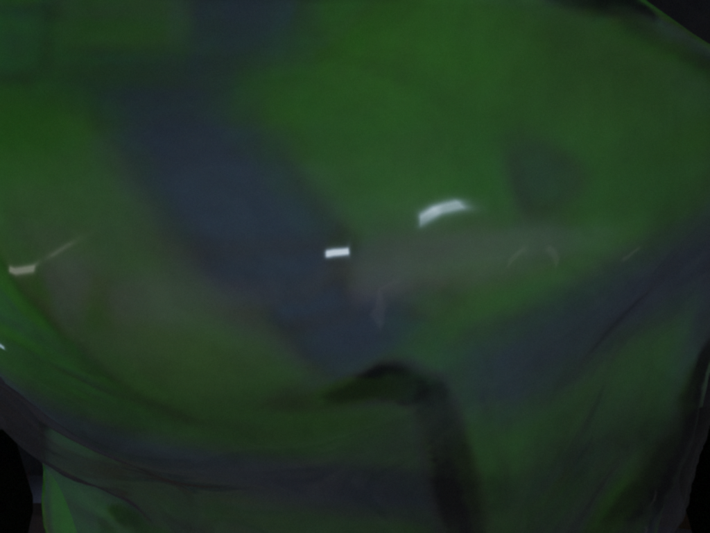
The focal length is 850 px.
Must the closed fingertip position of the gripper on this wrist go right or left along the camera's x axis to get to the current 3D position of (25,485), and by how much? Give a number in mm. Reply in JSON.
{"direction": "left", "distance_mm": 45}

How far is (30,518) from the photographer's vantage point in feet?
0.379

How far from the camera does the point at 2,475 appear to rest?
0.107 meters

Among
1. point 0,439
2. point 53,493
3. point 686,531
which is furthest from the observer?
point 686,531

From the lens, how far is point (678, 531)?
0.629ft

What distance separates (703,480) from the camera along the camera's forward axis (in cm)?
10.8

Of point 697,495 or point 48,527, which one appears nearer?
point 697,495

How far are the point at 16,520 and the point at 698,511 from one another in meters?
0.089

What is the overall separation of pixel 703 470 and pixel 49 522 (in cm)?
10.6

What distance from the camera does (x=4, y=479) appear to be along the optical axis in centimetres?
10.8

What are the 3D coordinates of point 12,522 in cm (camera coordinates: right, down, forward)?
(-4.5, 3.3, 11.0)

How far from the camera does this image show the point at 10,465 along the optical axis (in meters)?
0.110

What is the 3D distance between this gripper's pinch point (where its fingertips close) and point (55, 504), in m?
0.060

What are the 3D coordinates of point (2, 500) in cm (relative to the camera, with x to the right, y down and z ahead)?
(-4.5, 3.0, 10.7)

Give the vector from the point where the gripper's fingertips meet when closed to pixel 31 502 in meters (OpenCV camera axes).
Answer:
(-0.045, 0.007, 0.002)

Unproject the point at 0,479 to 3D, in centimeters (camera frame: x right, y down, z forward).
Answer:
(-4.5, 2.7, 10.7)

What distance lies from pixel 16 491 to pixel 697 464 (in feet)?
0.293

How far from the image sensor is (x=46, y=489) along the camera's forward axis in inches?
5.64

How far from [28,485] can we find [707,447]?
3.54 inches

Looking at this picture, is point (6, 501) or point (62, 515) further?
point (62, 515)

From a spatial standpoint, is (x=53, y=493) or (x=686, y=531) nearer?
(x=53, y=493)

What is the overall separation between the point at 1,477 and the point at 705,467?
8.9 cm

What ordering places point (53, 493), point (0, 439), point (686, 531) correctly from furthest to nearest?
1. point (686, 531)
2. point (53, 493)
3. point (0, 439)

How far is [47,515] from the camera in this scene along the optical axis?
0.146m

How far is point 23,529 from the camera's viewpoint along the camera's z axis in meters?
0.113

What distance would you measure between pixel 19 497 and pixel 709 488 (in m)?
0.090
